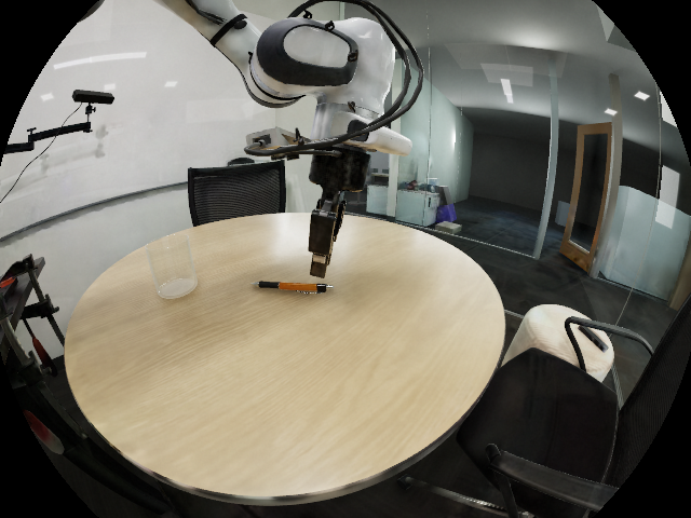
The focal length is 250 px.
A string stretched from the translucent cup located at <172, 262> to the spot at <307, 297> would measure 22 centimeters.
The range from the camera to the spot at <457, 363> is 24 centimeters.
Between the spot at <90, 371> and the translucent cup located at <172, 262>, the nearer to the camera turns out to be the spot at <90, 371>.
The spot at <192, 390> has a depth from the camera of 19 centimeters.
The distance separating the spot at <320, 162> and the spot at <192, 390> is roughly 29 centimeters.
